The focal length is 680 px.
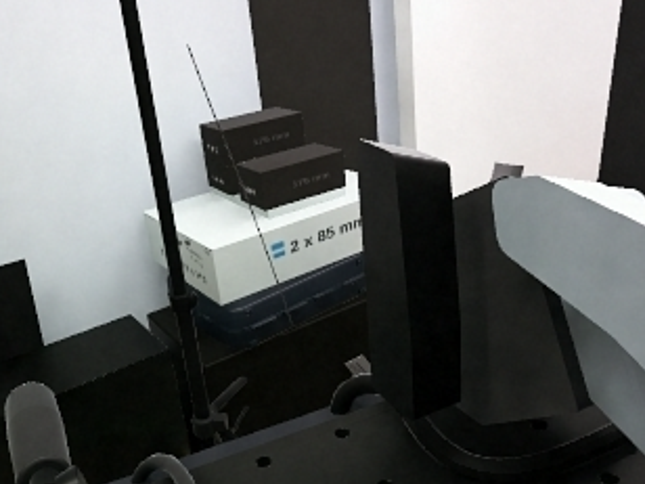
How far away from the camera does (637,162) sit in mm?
1151

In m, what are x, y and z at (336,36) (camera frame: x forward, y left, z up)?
(1.606, -0.029, 0.480)

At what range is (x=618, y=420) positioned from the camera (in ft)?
0.56

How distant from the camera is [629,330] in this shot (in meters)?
0.14

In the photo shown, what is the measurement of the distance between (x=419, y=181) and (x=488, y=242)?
0.03 meters

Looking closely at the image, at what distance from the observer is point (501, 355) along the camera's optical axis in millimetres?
197

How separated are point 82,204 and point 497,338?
129.5 cm

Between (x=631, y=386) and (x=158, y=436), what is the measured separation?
1225 millimetres

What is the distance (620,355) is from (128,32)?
0.81 meters

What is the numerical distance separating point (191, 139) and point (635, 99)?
858 millimetres

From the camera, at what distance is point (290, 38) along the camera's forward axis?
1538mm

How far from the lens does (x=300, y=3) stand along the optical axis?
1.53 meters

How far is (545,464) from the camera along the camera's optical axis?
206 mm

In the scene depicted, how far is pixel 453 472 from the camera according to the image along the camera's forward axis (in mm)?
210

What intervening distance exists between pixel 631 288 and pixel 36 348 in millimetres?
1322

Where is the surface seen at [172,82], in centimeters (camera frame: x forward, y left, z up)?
(141.2, 31.5, 33.2)

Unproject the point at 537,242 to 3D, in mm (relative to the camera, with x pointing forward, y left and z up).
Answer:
(157, -48, 0)

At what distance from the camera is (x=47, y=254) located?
1.35 m
